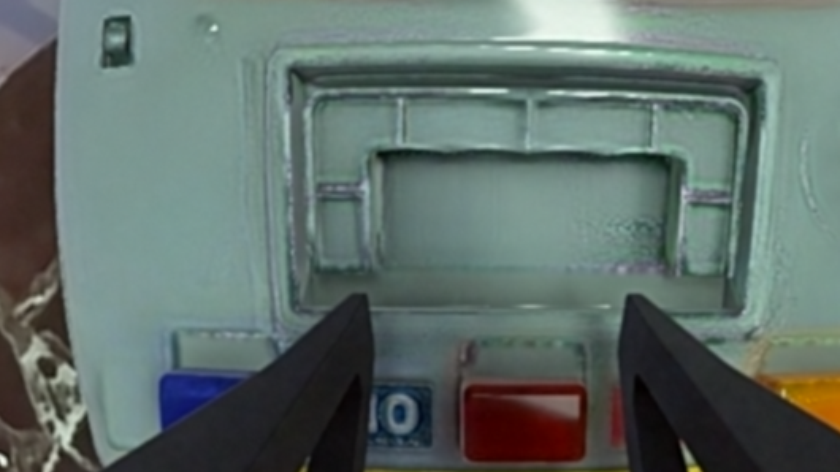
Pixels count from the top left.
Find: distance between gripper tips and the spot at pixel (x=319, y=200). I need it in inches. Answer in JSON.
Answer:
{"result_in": 2.1}
